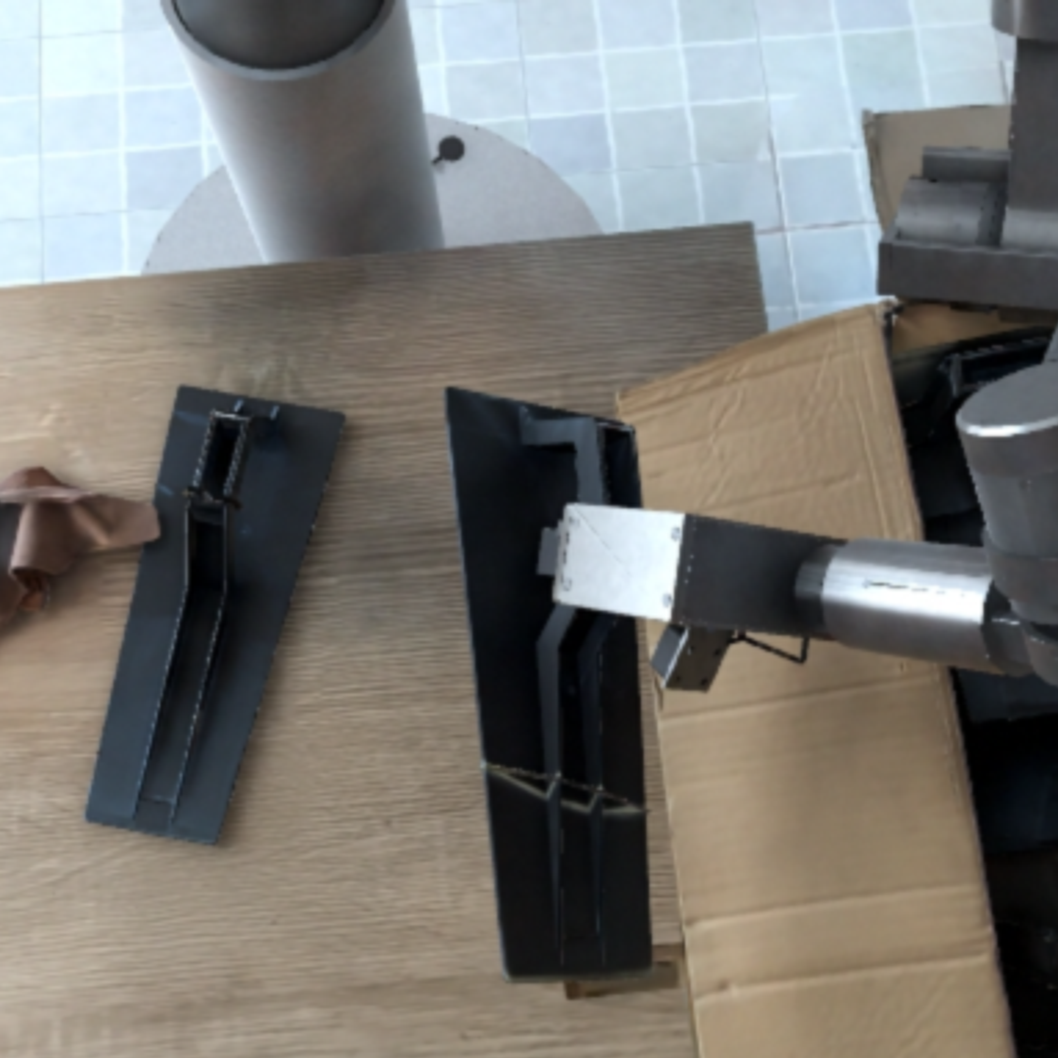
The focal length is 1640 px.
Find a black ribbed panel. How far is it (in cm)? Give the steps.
Pixel: (534, 758)
Edges: (538, 403), (593, 980)
Size in the image = √((593 - 538)² + (980 - 403)²) = 580 px
True size ≈ 29.4 cm
Distance = focal length · true size / size in the image = 1640 · 29.4 / 580 = 83.1 cm
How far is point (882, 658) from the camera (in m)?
0.893
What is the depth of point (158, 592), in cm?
109.0
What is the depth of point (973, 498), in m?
0.977
